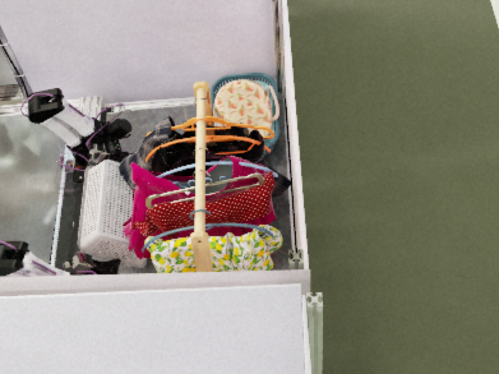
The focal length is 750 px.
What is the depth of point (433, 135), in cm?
360.5
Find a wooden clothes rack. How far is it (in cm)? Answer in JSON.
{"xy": [199, 238], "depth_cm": 200.2}
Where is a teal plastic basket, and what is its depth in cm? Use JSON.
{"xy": [236, 77], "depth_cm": 292.4}
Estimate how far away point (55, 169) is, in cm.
294.0
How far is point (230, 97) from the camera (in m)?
2.86
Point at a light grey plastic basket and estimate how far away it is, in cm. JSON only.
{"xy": [93, 235], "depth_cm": 249.0}
